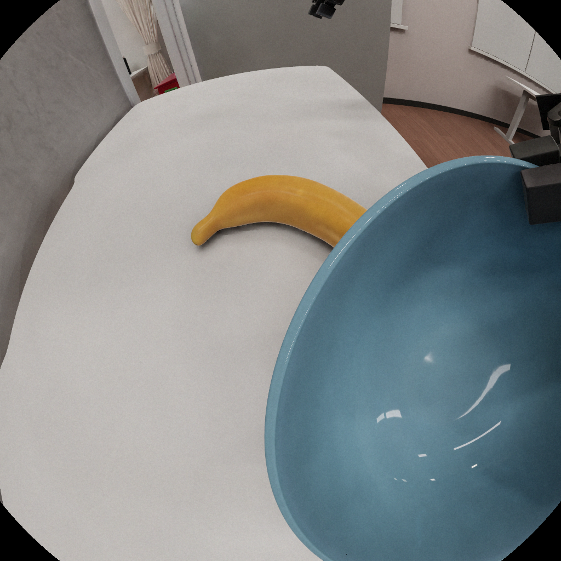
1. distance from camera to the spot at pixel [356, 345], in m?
0.095 m.
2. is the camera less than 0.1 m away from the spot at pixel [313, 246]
No.
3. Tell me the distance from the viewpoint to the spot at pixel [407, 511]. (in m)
0.062 m.
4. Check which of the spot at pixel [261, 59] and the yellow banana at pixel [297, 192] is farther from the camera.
The spot at pixel [261, 59].
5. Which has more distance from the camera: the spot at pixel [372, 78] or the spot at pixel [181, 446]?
The spot at pixel [372, 78].
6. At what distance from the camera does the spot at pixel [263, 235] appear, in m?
0.211 m.
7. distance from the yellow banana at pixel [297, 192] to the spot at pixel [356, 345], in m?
0.127 m.
